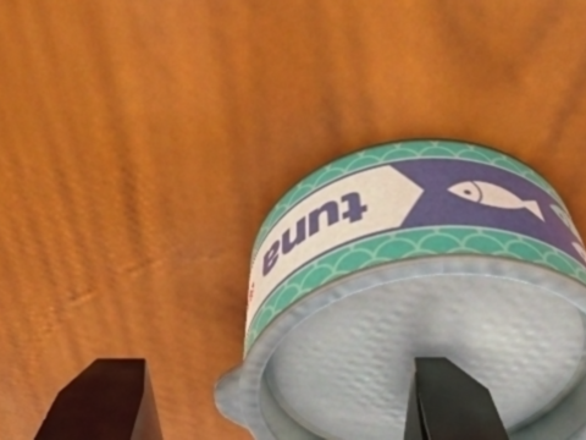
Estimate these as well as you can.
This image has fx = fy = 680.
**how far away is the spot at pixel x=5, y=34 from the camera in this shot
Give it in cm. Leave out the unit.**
10.5

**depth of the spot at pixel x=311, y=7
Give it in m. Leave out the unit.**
0.102

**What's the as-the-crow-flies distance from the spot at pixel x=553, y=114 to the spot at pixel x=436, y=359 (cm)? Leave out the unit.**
4.6

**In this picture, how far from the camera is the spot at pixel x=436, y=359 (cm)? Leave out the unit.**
11.1

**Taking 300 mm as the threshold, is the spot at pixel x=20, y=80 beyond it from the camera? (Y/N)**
N.

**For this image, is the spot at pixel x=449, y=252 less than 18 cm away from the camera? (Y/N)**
Y.

